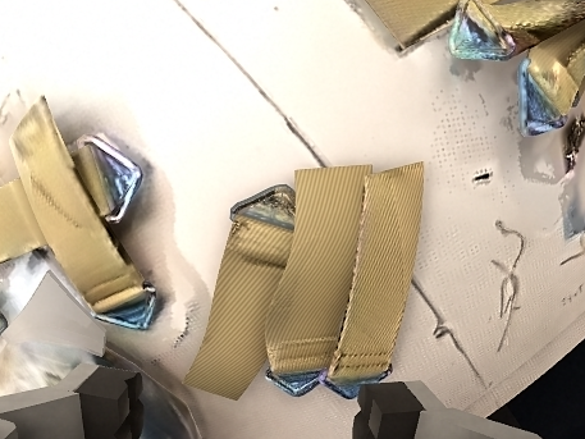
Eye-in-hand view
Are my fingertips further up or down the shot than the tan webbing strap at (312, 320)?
down
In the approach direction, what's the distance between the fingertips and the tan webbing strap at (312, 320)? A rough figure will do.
11 centimeters
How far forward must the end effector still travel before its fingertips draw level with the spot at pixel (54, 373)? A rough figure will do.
8 centimeters
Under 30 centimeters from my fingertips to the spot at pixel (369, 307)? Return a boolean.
true
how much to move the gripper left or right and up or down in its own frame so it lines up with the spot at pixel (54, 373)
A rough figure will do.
left: 10 centimeters, down: 4 centimeters
